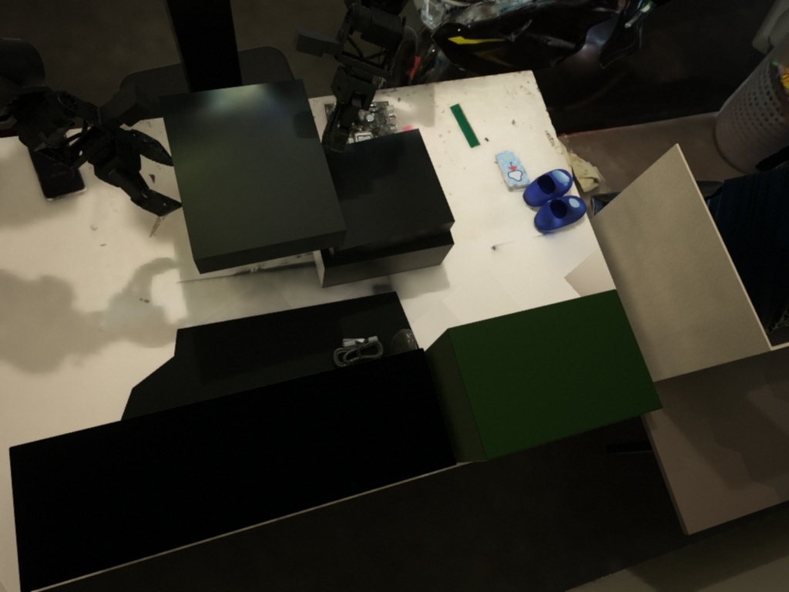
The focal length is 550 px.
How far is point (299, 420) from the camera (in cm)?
87.2
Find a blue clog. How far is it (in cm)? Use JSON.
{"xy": [554, 184], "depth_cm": 143.6}
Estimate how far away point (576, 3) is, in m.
1.75
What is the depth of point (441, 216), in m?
1.16
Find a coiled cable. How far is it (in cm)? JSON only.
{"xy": [350, 344], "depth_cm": 121.7}
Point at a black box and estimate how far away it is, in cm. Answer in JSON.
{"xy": [254, 159], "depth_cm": 100.1}
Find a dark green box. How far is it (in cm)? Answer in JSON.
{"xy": [536, 385], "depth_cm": 82.7}
